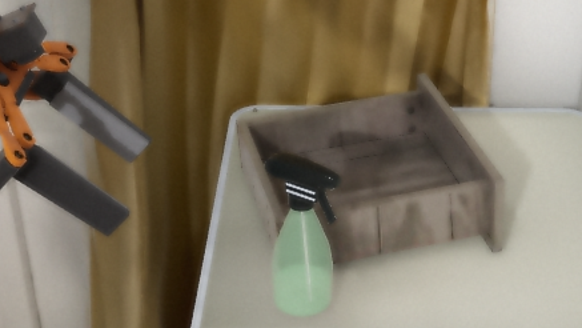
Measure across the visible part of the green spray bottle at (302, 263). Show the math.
Real span: about 7.4 cm
Edge pixels: (272, 263), (332, 263)
Span in pixels = 332 - 272 = 60 px
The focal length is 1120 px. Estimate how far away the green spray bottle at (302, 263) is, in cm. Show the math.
Depth = focal length * real span / span in pixels = 1120 * 7.4 / 60 = 138.1 cm
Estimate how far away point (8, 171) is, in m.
0.601
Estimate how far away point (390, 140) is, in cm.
171.5
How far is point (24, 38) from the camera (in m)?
0.619
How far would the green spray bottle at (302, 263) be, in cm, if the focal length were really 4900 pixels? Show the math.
Depth = focal length * real span / span in pixels = 4900 * 7.4 / 60 = 604.3 cm
